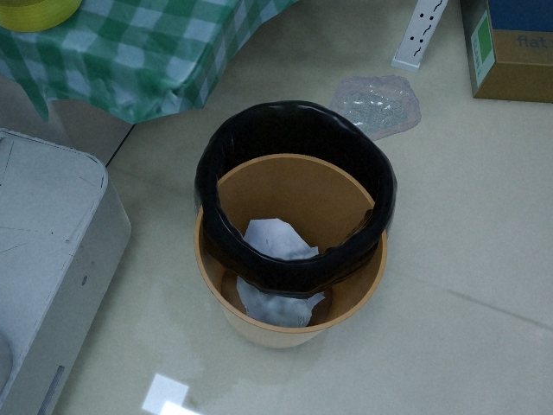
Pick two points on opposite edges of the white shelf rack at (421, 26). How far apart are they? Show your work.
True size ~ 5.0 cm
Opposite edges: (407, 27), (431, 37)
Apparent size = sqrt((431 - 407)**2 + (37 - 27)**2) = 26 px
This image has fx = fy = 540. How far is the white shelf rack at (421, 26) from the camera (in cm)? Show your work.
Depth = focal length * true size / apparent size = 540 * 5.0 / 26 = 103.8 cm
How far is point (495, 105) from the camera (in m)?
1.080
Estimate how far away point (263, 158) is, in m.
0.751
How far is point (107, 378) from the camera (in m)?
0.871
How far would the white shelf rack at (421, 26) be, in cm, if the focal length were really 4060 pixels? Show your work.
Depth = focal length * true size / apparent size = 4060 * 5.0 / 26 = 780.8 cm
